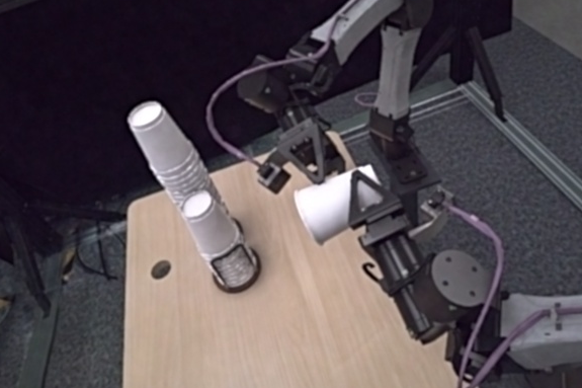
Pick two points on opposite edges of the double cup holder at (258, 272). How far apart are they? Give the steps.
Physical size ≈ 10.9 cm
Edges: (214, 283), (259, 256)
Apparent size = sqrt((259 - 214)^2 + (283 - 256)^2) = 52 px
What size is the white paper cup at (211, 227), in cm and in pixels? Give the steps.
Physical size ≈ 12.9 cm
Edges: (194, 192), (224, 252)
Apparent size = sqrt((224 - 194)^2 + (252 - 192)^2) = 67 px
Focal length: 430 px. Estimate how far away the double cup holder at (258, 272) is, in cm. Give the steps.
Depth = focal length * physical size / apparent size = 430 * 10.9 / 52 = 90.1 cm
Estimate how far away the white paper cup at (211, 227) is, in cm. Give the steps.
Depth = focal length * physical size / apparent size = 430 * 12.9 / 67 = 82.8 cm
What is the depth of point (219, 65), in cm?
219.4
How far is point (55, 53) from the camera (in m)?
1.96
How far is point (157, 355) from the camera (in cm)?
84.7
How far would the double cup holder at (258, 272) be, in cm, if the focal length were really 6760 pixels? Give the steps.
Depth = focal length * physical size / apparent size = 6760 * 10.9 / 52 = 1417.0 cm
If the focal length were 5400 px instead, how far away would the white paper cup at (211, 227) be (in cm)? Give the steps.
Depth = focal length * physical size / apparent size = 5400 * 12.9 / 67 = 1039.7 cm
